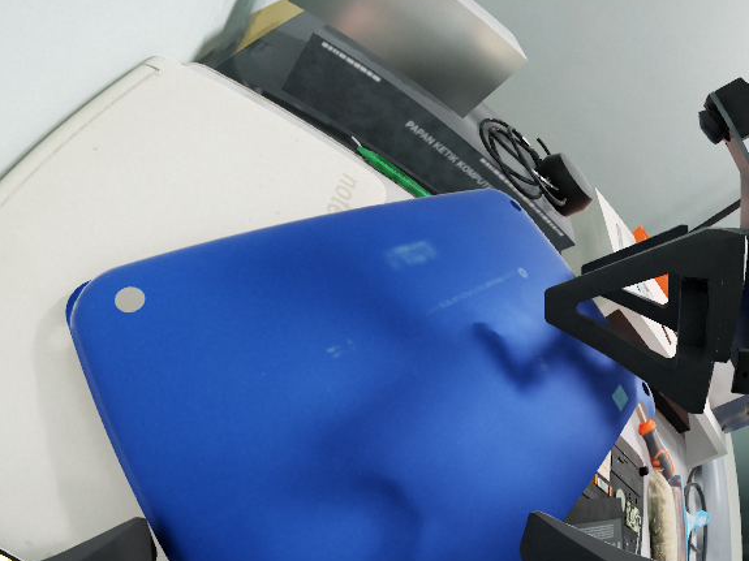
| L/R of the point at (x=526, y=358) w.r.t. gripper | right |
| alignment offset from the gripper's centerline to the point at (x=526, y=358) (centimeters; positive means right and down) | 8.4, -1.9 |
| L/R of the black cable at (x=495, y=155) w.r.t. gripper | right |
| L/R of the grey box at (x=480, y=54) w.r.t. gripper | right |
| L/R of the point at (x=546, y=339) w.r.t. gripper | right |
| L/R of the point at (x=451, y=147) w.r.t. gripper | right |
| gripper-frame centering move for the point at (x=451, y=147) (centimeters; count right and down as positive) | 8.9, -13.3 |
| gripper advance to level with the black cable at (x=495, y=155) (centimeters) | 25.5 |
